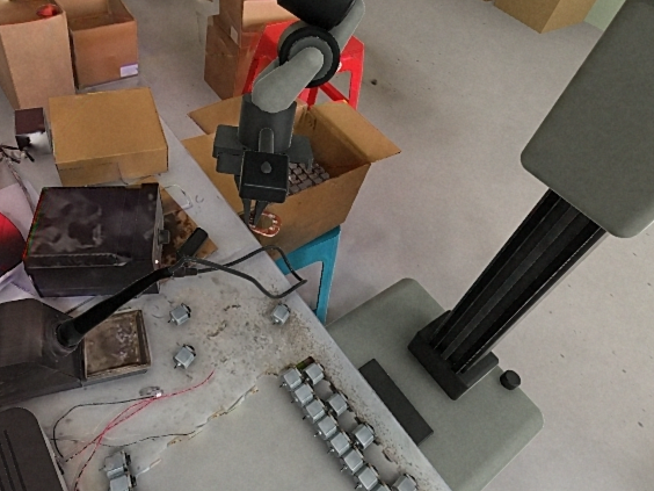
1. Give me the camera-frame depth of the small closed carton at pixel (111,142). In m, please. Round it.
approx. 0.66 m
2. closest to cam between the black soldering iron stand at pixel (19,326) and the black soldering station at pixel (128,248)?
the black soldering iron stand
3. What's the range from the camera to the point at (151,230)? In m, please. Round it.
approx. 0.55 m
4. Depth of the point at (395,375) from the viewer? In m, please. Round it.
approx. 1.29 m
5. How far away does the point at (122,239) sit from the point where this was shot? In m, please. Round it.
approx. 0.54 m
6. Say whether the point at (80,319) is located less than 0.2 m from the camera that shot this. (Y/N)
N
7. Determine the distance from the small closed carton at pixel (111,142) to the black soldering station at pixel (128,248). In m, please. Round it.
approx. 0.22 m
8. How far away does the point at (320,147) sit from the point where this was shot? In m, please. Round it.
approx. 1.15 m
